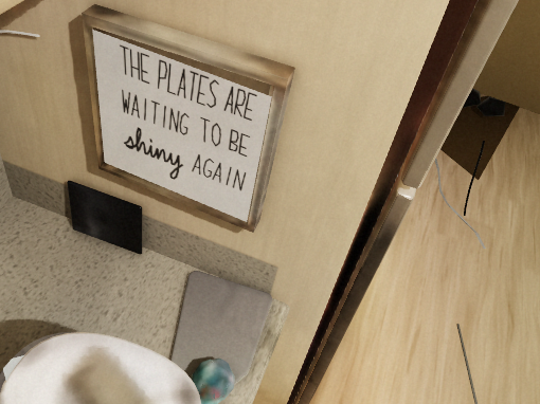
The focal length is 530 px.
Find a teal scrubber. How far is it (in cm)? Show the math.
Position in the image: (215, 379)
Edges: (205, 360), (222, 400)
Size in pixels = √((222 − 205)² + (400 − 360)²) = 43 px
Actual size ≈ 6.9 cm
Depth = focal length × actual size ÷ size in pixels = 530 × 6.9 ÷ 43 = 85.0 cm
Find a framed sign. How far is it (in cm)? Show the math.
Position in the image: (213, 166)
Edges: (90, 91), (276, 150)
Size in pixels = √((276 − 90)² + (150 − 91)²) = 195 px
Actual size ≈ 28.8 cm
Depth = focal length × actual size ÷ size in pixels = 530 × 28.8 ÷ 195 = 78.3 cm
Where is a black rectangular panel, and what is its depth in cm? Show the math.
Position in the image: (117, 218)
Edges: (70, 204), (141, 230)
Size in pixels = √((141 − 70)² + (230 − 204)²) = 76 px
Actual size ≈ 14.5 cm
Depth = focal length × actual size ÷ size in pixels = 530 × 14.5 ÷ 76 = 101.1 cm
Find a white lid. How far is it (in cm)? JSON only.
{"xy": [64, 378], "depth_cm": 58.4}
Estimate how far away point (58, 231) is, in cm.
103.2
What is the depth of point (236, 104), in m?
0.698
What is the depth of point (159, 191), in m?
0.866
